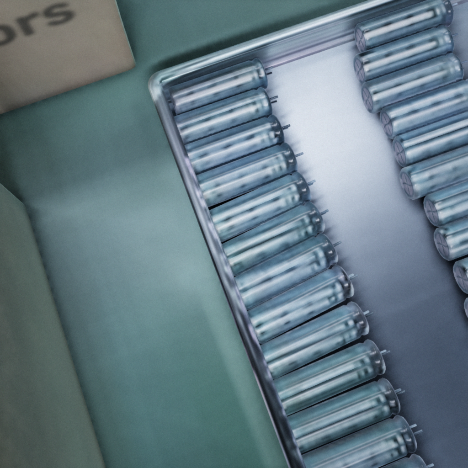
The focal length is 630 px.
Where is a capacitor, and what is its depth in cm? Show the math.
Location: (299, 312)
Edge pixels: (296, 285), (312, 317)
Size in pixels = sqrt((312 - 296)^2 + (317 - 285)^2) = 36 px
Physical size: about 1.3 cm
Depth = focal length * physical size / size in pixels = 630 * 1.3 / 36 = 22.8 cm
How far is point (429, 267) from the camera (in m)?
0.249
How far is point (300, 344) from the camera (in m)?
0.227
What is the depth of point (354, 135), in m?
0.266
